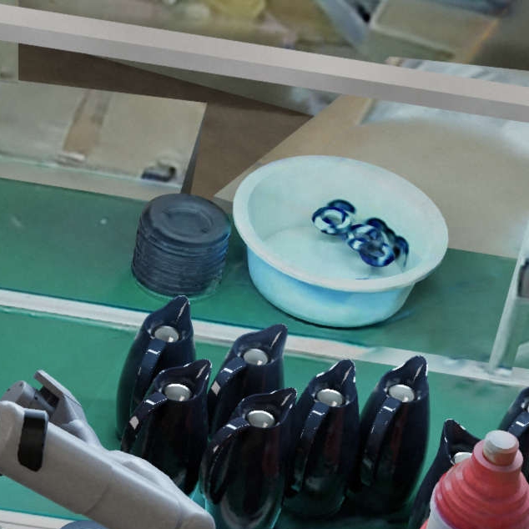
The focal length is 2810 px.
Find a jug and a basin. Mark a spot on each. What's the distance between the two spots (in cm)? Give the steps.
Jug: pixel (405, 448), depth ≈ 441.6 cm
Basin: pixel (306, 213), depth ≈ 504.1 cm
Offset across the image ≈ 41.6 cm
Depth offset = 504.1 − 441.6 = 62.5 cm
Total distance = √(offset across the image² + depth offset²) = √(41.6² + 62.5²) = 75.1 cm
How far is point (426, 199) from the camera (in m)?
4.97
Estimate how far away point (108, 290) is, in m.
4.84
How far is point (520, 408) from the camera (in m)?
4.41
